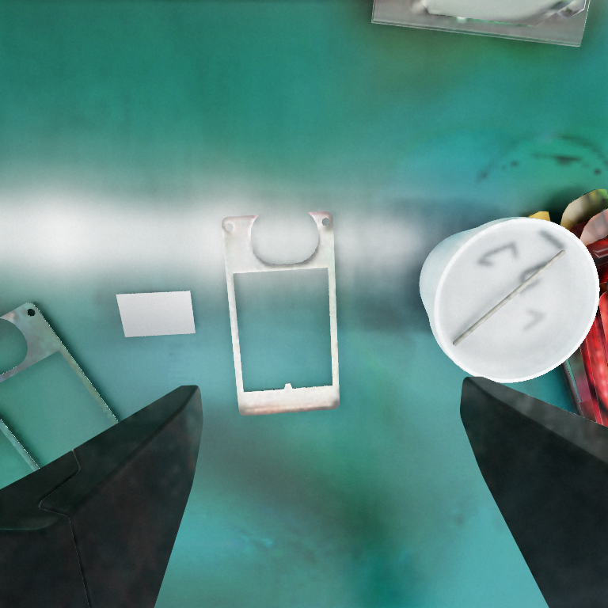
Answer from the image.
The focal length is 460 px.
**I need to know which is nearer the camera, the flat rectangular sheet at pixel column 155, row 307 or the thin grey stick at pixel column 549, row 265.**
The nearer one is the thin grey stick.

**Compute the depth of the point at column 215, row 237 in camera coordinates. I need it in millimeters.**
The camera is 209 millimeters from the point at column 215, row 237.

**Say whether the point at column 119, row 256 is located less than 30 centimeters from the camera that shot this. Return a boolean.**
true

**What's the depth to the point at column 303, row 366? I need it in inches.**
8.9 inches, roughly.

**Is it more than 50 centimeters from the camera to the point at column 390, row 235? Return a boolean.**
false

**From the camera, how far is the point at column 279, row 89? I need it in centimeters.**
Somewhere near 19.6 centimeters.

